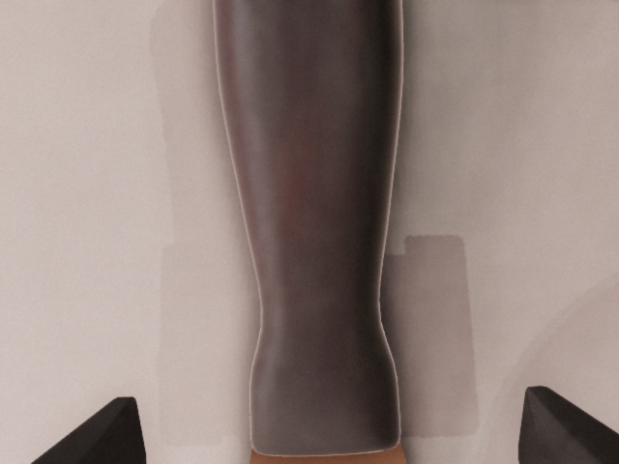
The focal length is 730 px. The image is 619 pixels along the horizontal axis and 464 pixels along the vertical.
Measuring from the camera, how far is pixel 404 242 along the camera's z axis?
14.4cm

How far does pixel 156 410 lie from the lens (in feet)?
0.485

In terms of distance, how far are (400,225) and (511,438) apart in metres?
0.049

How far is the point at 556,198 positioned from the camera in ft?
0.468

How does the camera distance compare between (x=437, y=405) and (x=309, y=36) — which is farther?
(x=437, y=405)

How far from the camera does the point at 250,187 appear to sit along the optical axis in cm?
12.5

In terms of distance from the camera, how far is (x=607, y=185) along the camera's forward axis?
142 mm

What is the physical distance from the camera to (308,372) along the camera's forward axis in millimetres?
132

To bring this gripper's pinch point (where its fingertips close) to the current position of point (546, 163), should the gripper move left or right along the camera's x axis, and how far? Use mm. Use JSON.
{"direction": "right", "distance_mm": 42}

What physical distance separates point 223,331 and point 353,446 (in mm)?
34

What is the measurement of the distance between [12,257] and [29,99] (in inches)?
1.22

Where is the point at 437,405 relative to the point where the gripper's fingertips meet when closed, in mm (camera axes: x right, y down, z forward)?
(23, 6, 35)

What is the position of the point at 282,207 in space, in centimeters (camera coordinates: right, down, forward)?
(-0.4, -0.4, 12.4)

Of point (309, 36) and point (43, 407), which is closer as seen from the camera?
point (309, 36)

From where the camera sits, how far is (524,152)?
14.1cm

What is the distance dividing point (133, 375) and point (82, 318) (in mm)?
15

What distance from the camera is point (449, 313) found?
14.6 centimetres

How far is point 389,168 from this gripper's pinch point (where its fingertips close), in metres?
0.044

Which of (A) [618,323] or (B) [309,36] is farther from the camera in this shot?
(A) [618,323]

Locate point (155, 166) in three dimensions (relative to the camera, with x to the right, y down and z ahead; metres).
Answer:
(-0.030, -0.013, 0.141)

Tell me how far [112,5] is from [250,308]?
63 mm

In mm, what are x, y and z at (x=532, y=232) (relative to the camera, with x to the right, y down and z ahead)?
(43, 0, 143)

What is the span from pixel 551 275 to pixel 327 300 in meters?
0.047

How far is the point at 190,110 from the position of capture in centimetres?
14.0
